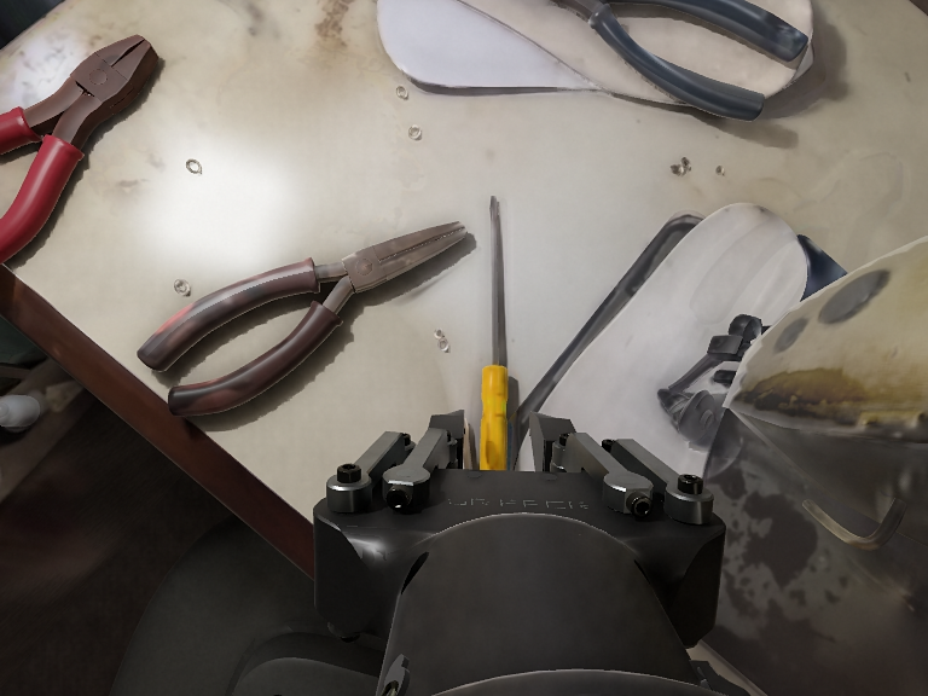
Which ways, and how much each, should the gripper shift so its fingertips land on the red handled pliers seen at column 73, row 108?
a: 20.0 cm to the left / 14.0 cm up / 3.3 cm forward
b: 20.0 cm to the left / 14.0 cm down / 3.3 cm forward
c: 20.0 cm to the right / 14.0 cm down / 3.3 cm forward
d: 20.0 cm to the right / 14.0 cm up / 3.3 cm forward
=> a: 20.0 cm to the left / 14.0 cm up / 3.3 cm forward
Is the diagonal cutters seen at column 732, row 97 leftward or rightward of the gripper?
a: left
b: right
=> b: right
on the wrist cam picture how far up or down is the diagonal cutters seen at column 732, row 97 from where the fingers aim
a: 15.4 cm down
b: 15.4 cm up
=> b: 15.4 cm up
What up/down adjustment of the end effector, in its own frame, centers it on the yellow handled screwdriver seen at column 492, row 452?
=> 1.9 cm down
